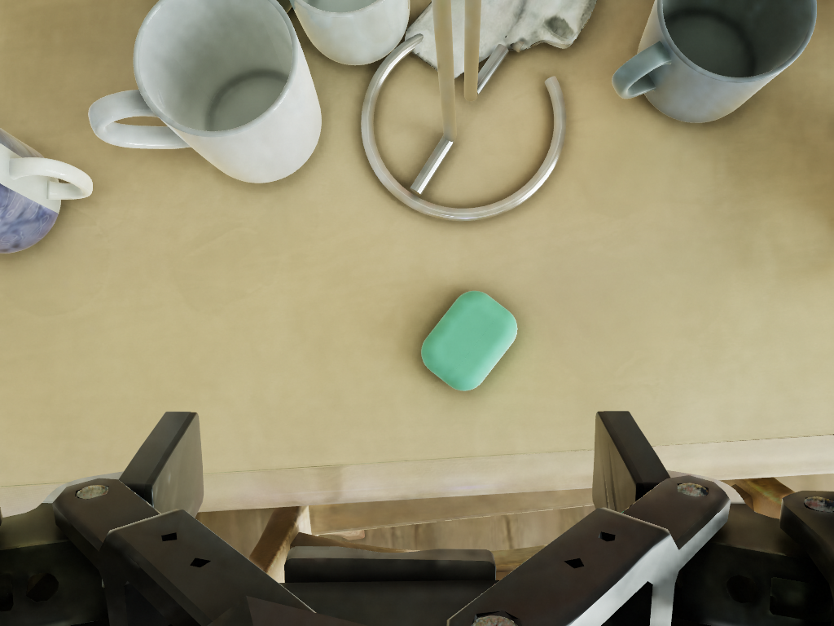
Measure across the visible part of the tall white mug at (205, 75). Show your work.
Physical size ≈ 11.2 cm
Edges: (133, 55), (319, 107)
Size in the image = √((319 - 133)² + (107 - 55)²) = 193 px
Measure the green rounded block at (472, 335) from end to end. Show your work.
Physical size ≈ 6.0 cm
Edges: (439, 378), (498, 303)
Size in the image = √((498 - 439)² + (378 - 303)²) = 95 px
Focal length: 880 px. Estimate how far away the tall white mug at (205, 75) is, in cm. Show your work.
Distance from the camera = focal length · physical size / size in the image = 880 · 11.2 / 193 = 51.1 cm
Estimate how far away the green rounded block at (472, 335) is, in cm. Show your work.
Distance from the camera = focal length · physical size / size in the image = 880 · 6.0 / 95 = 55.6 cm
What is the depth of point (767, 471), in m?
0.556
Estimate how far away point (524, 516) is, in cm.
131.2
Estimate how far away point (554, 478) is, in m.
0.558
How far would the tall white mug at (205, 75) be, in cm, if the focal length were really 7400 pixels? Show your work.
Distance from the camera = focal length · physical size / size in the image = 7400 · 11.2 / 193 = 429.4 cm
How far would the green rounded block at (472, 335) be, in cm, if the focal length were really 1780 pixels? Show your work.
Distance from the camera = focal length · physical size / size in the image = 1780 · 6.0 / 95 = 112.4 cm
